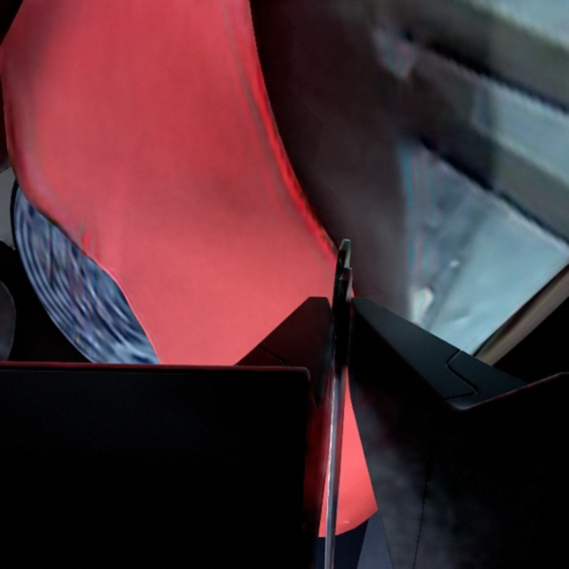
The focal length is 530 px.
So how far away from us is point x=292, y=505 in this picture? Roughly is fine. 4cm
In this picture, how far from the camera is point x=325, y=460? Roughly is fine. 13cm
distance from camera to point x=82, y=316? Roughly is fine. 20cm
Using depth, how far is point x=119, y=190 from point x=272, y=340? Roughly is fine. 9cm
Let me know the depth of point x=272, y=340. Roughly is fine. 8cm
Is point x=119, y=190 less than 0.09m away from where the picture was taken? No
